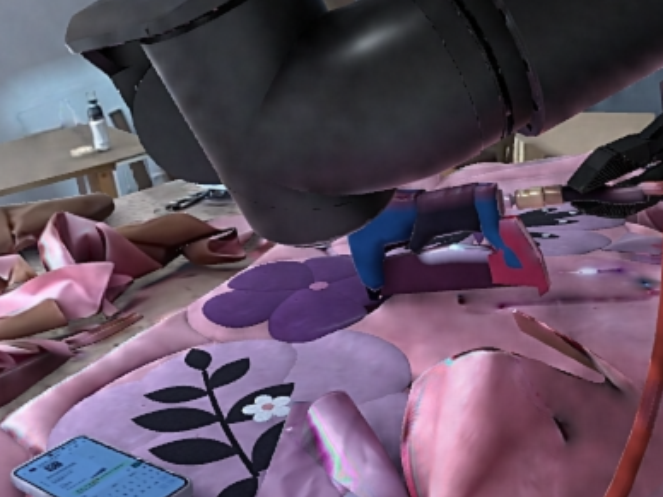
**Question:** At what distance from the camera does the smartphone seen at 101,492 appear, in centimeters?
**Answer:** Around 61.1 cm.

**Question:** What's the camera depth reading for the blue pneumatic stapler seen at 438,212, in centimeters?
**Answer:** Looks like 84.7 cm.

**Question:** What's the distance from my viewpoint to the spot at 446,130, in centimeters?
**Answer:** About 29.7 cm from the camera.

